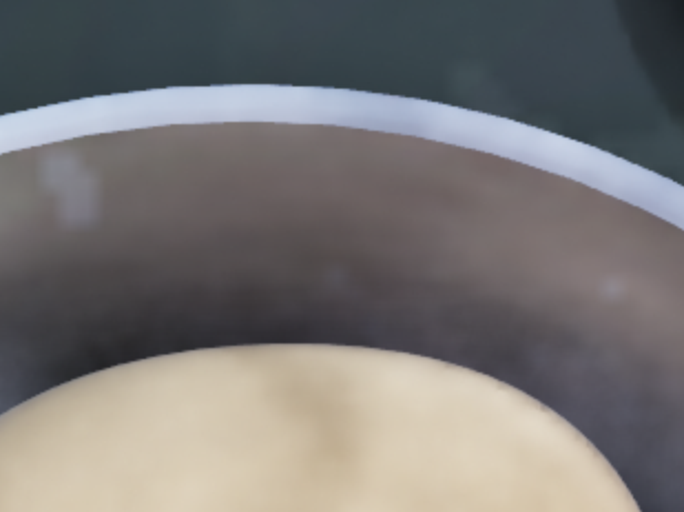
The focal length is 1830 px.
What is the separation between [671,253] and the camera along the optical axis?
12.6cm

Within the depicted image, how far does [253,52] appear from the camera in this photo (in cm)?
18.6

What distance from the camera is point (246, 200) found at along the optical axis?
0.138 metres

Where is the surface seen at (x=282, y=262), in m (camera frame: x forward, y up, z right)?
(0.147, -0.001, -0.005)

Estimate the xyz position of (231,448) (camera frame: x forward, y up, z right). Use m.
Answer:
(0.127, -0.013, -0.008)

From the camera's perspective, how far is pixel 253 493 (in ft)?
0.409

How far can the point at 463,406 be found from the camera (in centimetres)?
13.2

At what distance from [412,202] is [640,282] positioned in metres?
0.018

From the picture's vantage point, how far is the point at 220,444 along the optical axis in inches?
5.02

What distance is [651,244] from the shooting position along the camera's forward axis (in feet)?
0.415

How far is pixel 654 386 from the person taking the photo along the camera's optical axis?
0.144 m

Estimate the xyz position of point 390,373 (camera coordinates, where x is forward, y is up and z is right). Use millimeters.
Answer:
(134, -9, 4)

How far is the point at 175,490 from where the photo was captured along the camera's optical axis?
0.412ft
